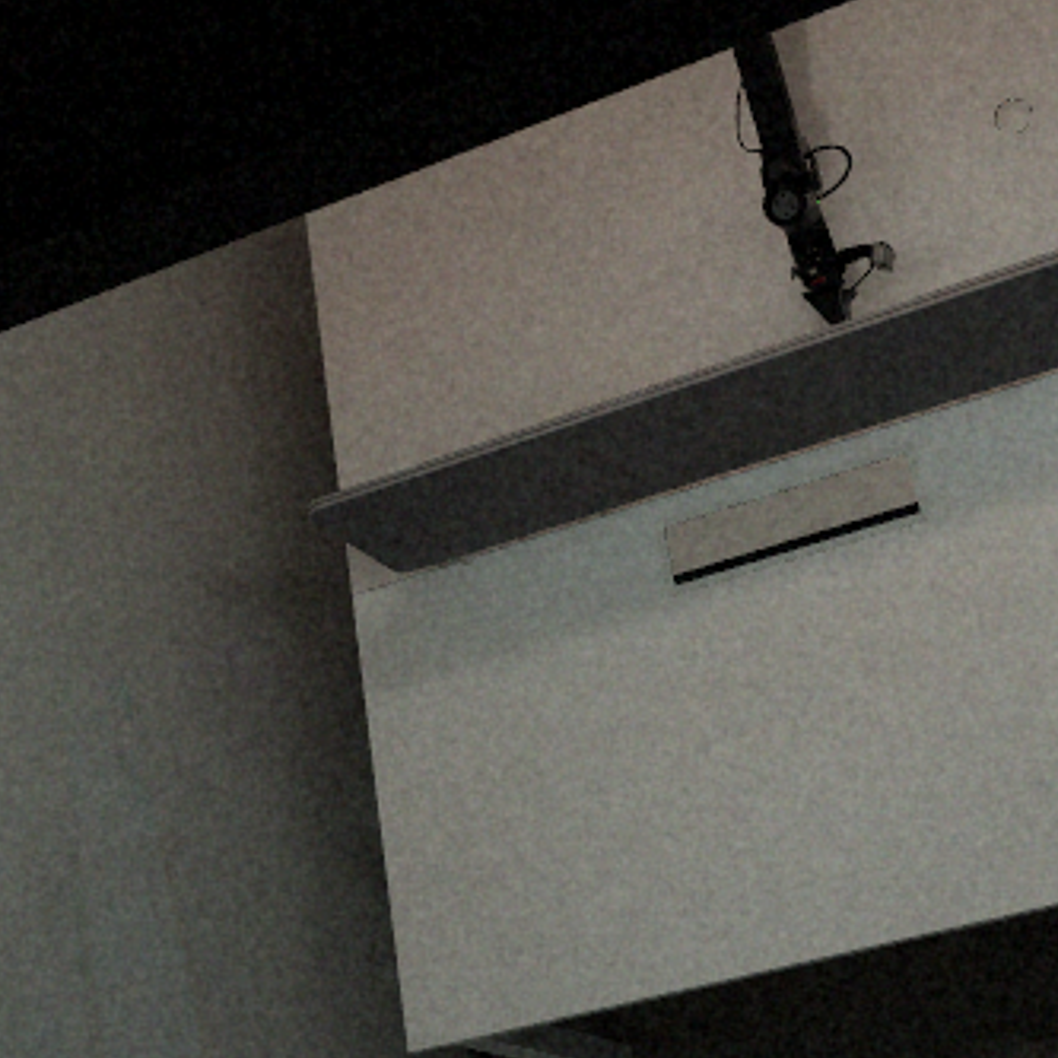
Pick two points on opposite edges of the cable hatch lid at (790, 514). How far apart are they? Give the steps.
Actual size ≈ 36.4 cm
Edges: (670, 551), (911, 477)
Size in pixels = √((911 - 670)² + (551 - 477)²) = 252 px
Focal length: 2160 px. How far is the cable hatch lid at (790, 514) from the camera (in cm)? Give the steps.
Distance = focal length · actual size / size in pixels = 2160 · 36.4 / 252 = 312.0 cm
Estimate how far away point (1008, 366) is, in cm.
291.2
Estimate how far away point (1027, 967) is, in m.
3.454
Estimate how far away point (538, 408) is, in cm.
332.6
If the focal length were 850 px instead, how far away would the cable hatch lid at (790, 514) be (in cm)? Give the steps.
Distance = focal length · actual size / size in pixels = 850 · 36.4 / 252 = 122.8 cm
